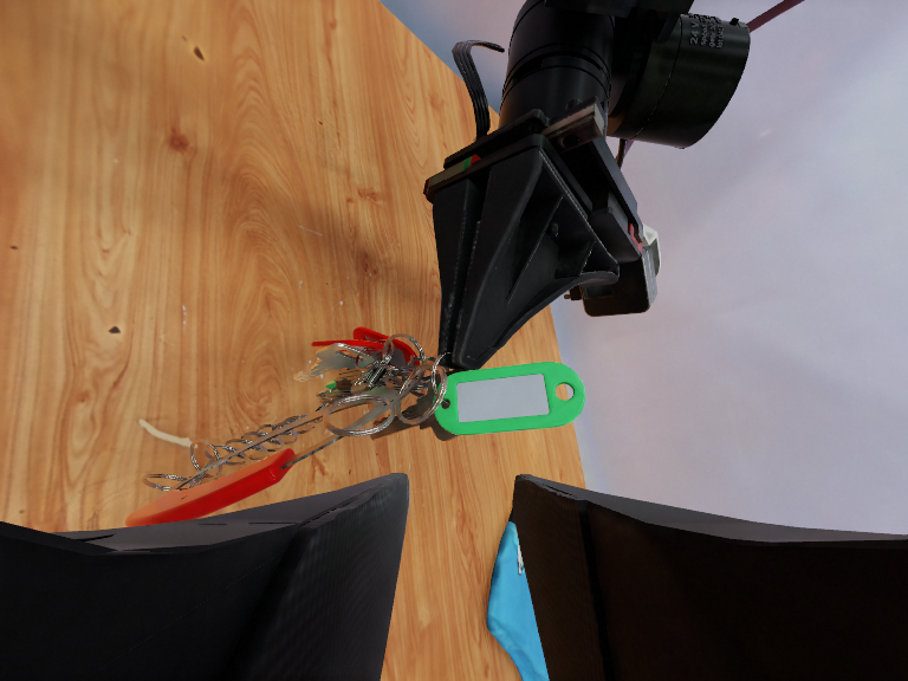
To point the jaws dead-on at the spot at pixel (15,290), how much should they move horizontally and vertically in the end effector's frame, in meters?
left: 0.229 metres, up: 0.014 metres
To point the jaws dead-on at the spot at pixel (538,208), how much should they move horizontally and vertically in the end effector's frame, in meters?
right: 0.033 metres, up: 0.055 metres
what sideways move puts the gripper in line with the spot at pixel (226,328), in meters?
left: 0.166 metres
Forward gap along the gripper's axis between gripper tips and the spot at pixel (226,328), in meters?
0.159 metres
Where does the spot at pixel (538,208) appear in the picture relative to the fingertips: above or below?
above
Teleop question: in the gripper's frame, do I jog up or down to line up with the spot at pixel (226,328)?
down
